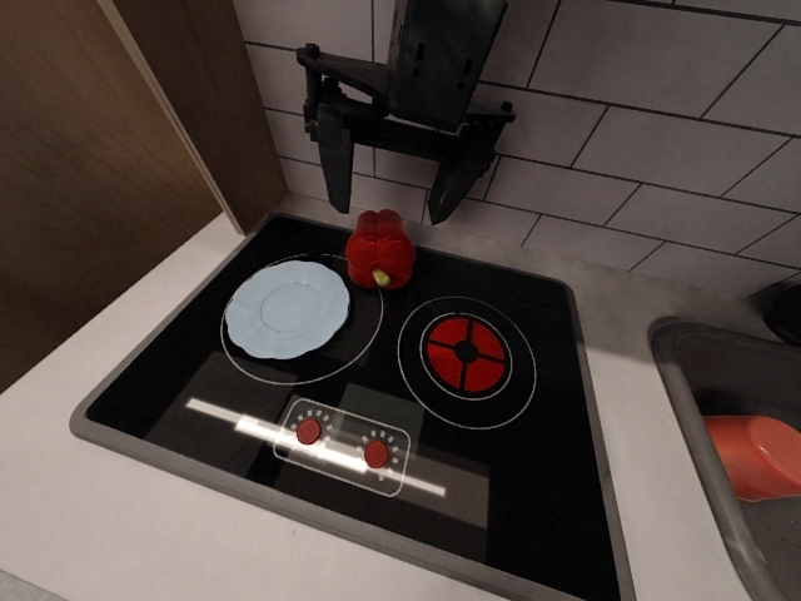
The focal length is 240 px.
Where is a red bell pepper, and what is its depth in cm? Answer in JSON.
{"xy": [386, 241], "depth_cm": 15.1}
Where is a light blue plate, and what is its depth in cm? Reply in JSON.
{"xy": [298, 304], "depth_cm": 16.9}
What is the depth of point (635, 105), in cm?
14.2
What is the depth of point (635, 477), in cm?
12.9
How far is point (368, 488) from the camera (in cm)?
11.5
